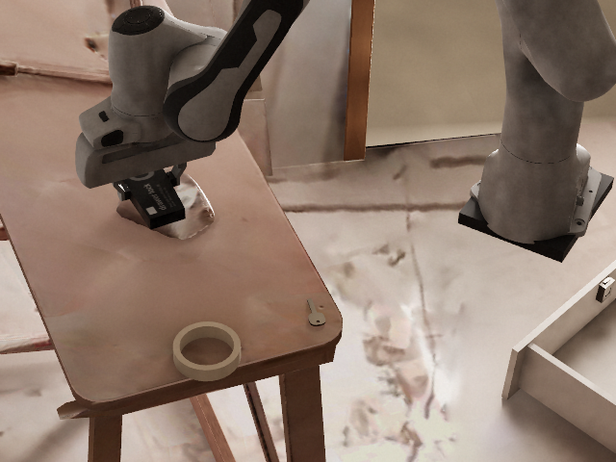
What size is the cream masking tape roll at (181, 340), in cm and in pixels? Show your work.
True span ≈ 9.1 cm
Opposite edges: (173, 351), (240, 351)
Span in the image = 240 - 173 = 67 px
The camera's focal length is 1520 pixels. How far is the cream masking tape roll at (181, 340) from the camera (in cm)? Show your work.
Depth = focal length × true span / span in the image = 1520 × 9.1 / 67 = 206.4 cm
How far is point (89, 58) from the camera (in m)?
2.59
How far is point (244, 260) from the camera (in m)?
2.22
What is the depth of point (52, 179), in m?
2.35
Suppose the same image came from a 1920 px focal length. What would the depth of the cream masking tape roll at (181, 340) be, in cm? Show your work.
Depth = focal length × true span / span in the image = 1920 × 9.1 / 67 = 260.8 cm
